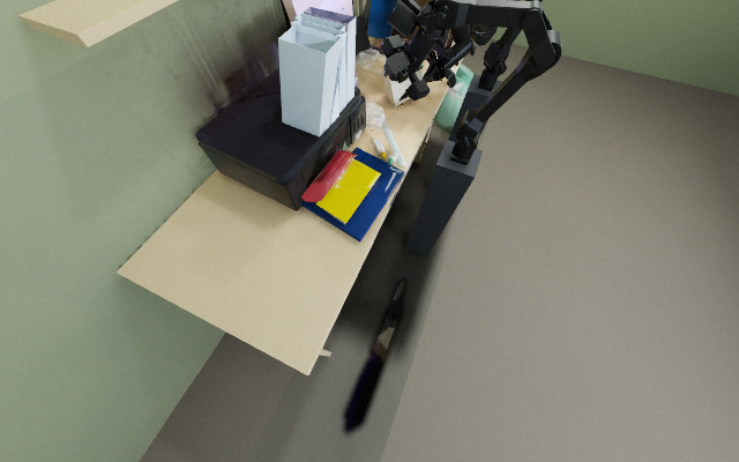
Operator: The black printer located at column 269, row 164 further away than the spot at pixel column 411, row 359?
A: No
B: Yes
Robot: A
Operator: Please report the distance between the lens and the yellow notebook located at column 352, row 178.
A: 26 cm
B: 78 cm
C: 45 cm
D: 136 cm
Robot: B
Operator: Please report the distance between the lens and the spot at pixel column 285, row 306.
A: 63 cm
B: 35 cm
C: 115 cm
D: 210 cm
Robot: A
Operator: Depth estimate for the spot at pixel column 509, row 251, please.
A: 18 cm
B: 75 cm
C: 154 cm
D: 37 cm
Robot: C
